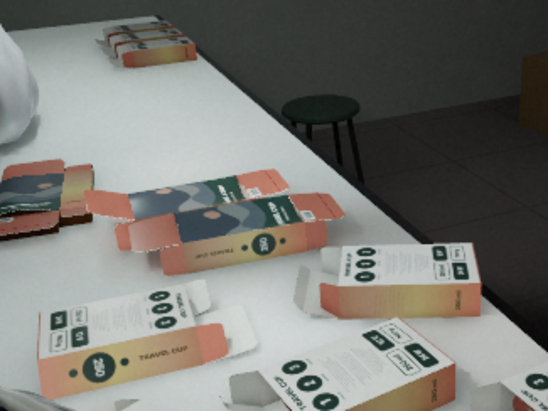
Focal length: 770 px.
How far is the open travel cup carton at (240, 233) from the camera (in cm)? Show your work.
Real size ~ 32.6 cm
Opposite edges: (135, 251), (345, 216)
Size in pixels = sqrt((345 - 135)**2 + (251 - 216)**2) = 213 px
Depth = focal length * real size / size in pixels = 770 * 32.6 / 213 = 117.8 cm
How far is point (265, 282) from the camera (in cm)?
114.6
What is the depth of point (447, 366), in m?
0.857
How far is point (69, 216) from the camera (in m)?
1.335
